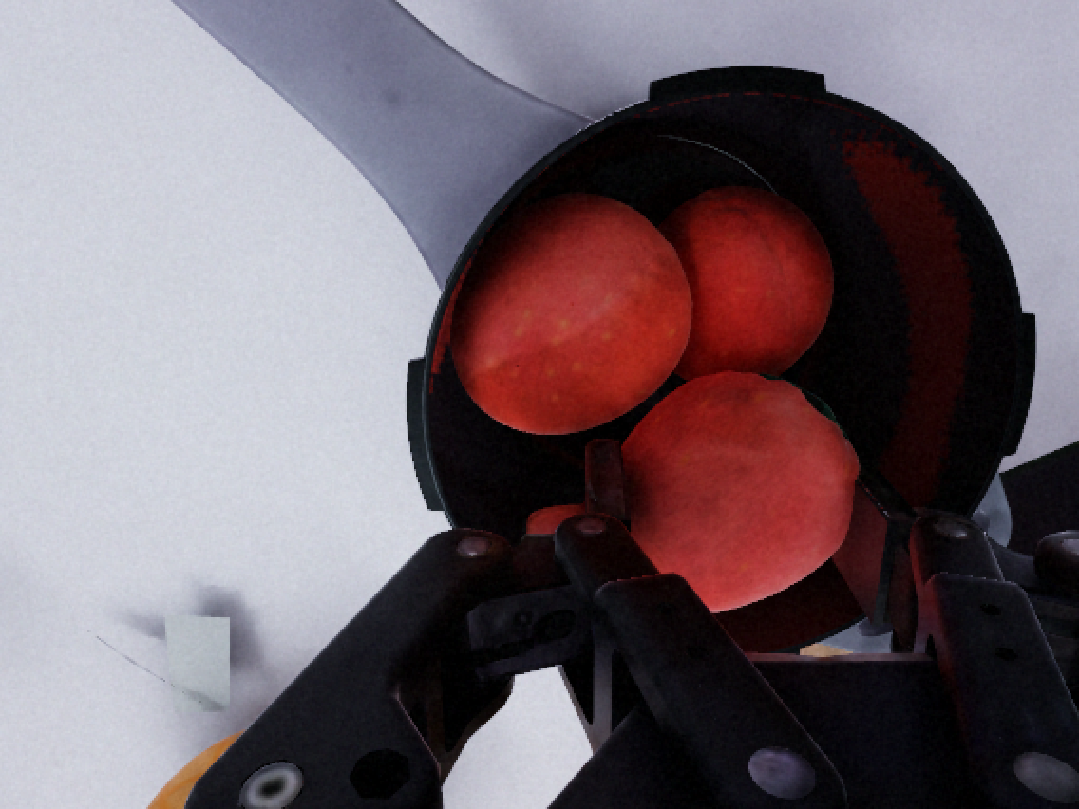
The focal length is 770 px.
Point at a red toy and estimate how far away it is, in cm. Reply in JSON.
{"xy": [530, 333], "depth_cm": 14.2}
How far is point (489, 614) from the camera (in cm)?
11.5
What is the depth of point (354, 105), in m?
0.124
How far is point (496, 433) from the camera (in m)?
0.203
